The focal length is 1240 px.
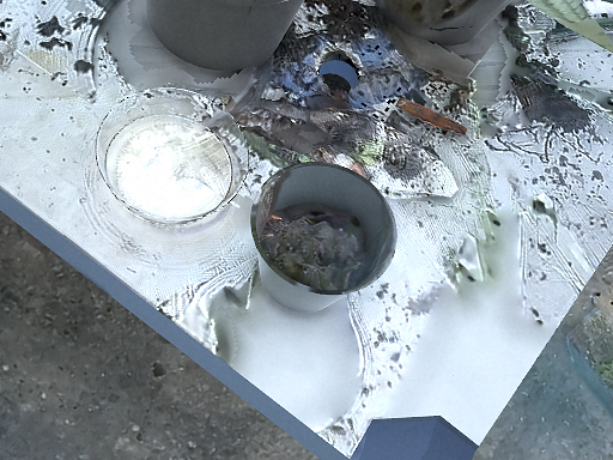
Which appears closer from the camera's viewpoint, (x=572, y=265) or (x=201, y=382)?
(x=572, y=265)

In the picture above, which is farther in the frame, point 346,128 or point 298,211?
point 346,128

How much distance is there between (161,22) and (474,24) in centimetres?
32.7

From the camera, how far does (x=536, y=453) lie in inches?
69.60

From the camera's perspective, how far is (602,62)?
4.449ft

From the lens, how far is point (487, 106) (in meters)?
1.294

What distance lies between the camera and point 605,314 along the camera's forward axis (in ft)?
6.239

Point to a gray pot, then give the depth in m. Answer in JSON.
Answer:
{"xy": [321, 218], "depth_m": 1.126}

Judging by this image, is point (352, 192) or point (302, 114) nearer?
point (352, 192)

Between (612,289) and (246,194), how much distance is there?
36.43 inches

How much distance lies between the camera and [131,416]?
1664 mm

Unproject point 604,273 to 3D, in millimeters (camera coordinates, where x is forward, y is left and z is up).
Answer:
(1936, -466, -69)

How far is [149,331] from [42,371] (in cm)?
15.7

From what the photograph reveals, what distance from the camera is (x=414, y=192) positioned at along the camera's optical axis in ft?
4.003

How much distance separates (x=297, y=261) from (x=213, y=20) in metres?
0.244

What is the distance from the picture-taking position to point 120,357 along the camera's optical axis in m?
1.700

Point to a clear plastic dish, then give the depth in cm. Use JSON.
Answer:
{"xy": [196, 162], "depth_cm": 118.5}

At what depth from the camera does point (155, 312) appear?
3.643ft

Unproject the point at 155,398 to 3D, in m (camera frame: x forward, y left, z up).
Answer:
(1.683, 0.206, -0.229)
